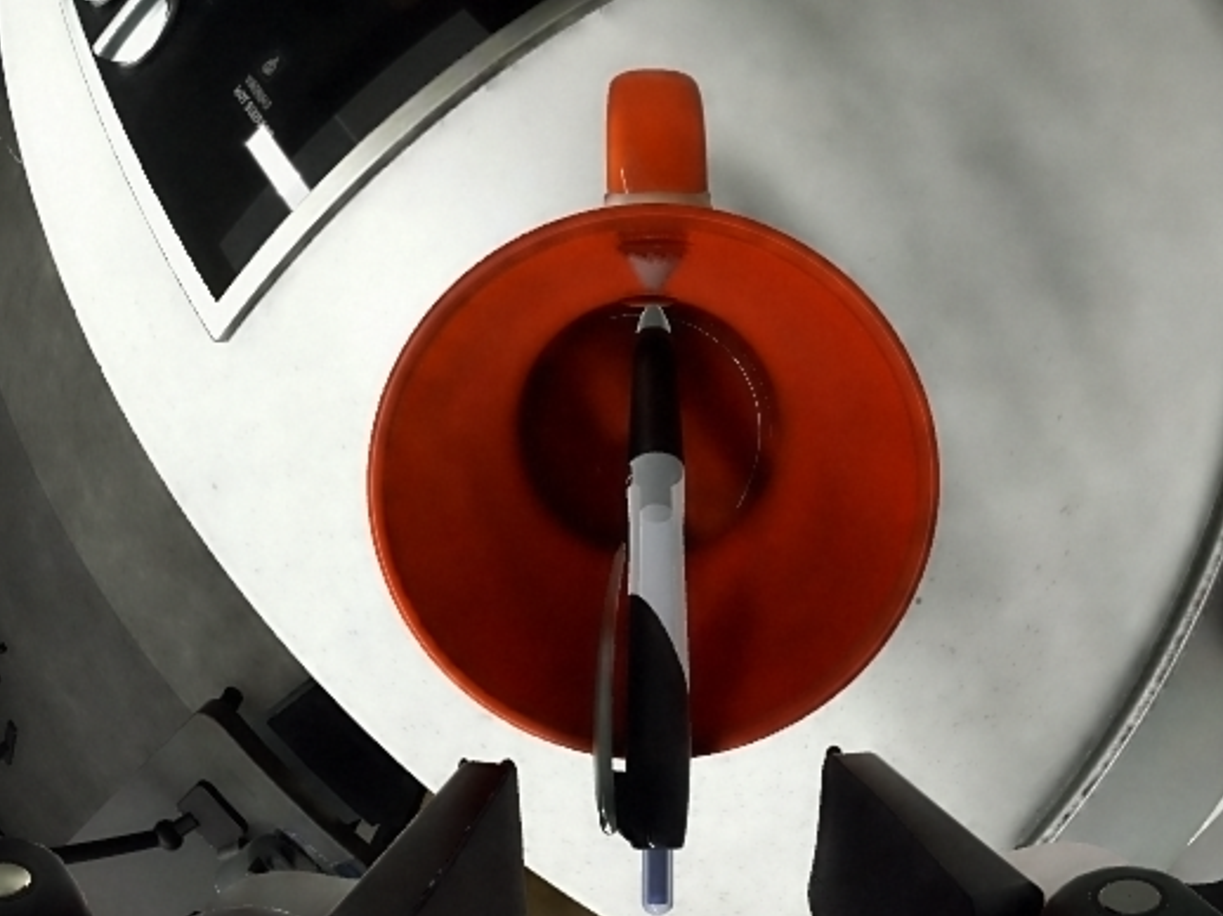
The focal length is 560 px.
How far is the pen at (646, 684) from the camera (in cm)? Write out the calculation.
Physical size ≈ 1.4 cm
Edges: (594, 684), (688, 684)
Size in the image = 688 - 594 = 94 px
Distance from the camera = focal length × physical size / size in the image = 560 × 1.4 / 94 = 8.3 cm
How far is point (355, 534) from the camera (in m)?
0.177
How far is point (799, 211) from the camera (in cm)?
15.2
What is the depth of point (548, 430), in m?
0.160
